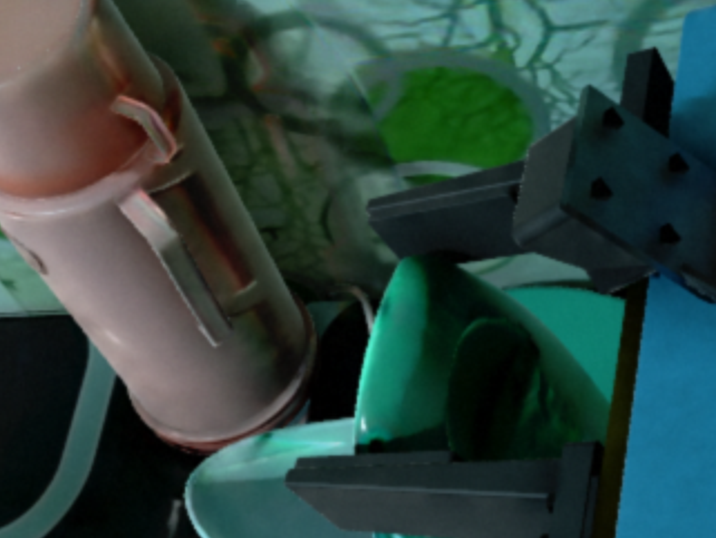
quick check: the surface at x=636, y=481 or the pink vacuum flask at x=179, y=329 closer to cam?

The nearer one is the surface at x=636, y=481.

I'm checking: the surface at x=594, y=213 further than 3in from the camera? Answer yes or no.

yes

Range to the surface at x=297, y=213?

25.8in or so.

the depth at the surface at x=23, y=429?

The depth is 28.0in.

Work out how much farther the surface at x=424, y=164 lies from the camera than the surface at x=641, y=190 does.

The surface at x=424, y=164 is 16.0in farther back.

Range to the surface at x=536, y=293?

Its depth is about 25.7in.

